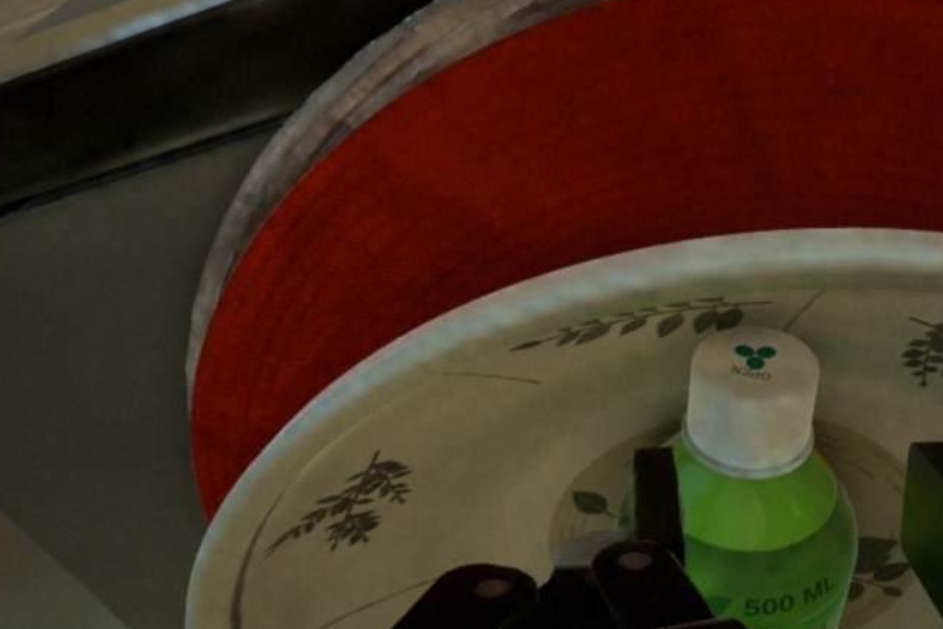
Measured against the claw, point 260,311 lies left.
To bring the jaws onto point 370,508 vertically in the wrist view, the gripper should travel forty-nine millimetres down.
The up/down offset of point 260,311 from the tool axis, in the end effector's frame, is nine millimetres up.
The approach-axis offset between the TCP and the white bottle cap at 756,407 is forty-three millimetres.
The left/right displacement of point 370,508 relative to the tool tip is one hundred two millimetres to the left.
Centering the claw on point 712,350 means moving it eight millimetres to the left and eight millimetres up.
